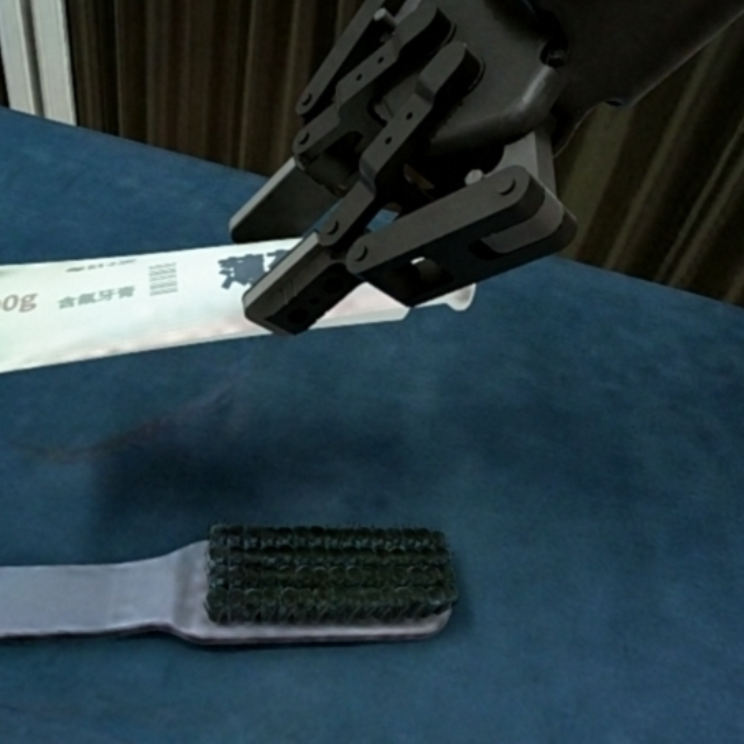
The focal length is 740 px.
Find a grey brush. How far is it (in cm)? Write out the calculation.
Pixel: (396, 565)
Opposite edges: (205, 540), (205, 644)
Span in the image = 644 - 540 = 104 px
Real span ≈ 3.8 cm
Depth = focal length · real span / span in the image = 740 · 3.8 / 104 = 27.0 cm
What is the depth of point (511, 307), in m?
0.445
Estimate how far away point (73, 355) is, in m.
0.232
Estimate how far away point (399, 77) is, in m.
0.231
